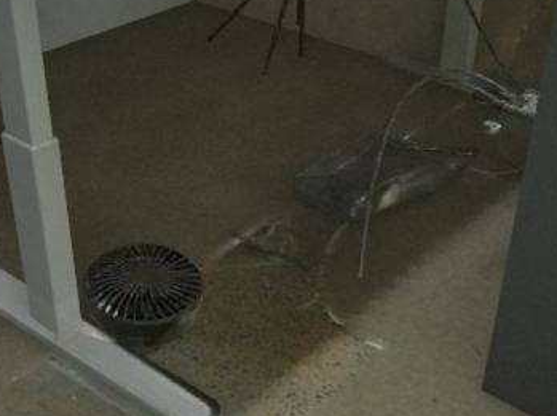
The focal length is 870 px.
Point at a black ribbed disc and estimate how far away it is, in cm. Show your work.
Position in the image: (141, 294)
Edge pixels: (83, 295), (202, 295)
Apparent size = 202 - 83 = 119 px
Physical size ~ 20.0 cm
Depth = focal length * physical size / apparent size = 870 * 20.0 / 119 = 146.2 cm
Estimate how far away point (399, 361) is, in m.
1.45
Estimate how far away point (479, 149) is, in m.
2.09
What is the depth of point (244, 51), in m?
2.61
